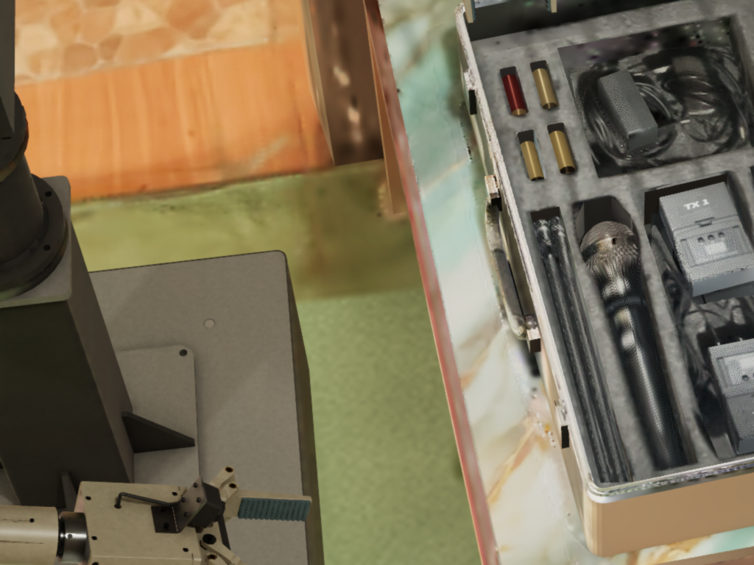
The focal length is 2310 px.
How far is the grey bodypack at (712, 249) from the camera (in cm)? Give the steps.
Actual size ~ 9.1 cm
Endpoints: (689, 190), (727, 287)
Size in the image = sqrt((727 - 689)**2 + (287 - 190)**2) = 104 px
Depth = focal length * actual size / size in the image = 2310 * 9.1 / 104 = 202.1 cm
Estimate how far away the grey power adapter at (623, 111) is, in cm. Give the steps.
Actual size ~ 3.4 cm
Endpoints: (611, 118), (644, 100)
Size in the image = sqrt((644 - 611)**2 + (118 - 100)**2) = 38 px
Depth = focal length * actual size / size in the image = 2310 * 3.4 / 38 = 206.7 cm
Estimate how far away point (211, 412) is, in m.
2.49
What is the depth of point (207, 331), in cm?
254.7
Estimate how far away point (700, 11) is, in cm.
204.3
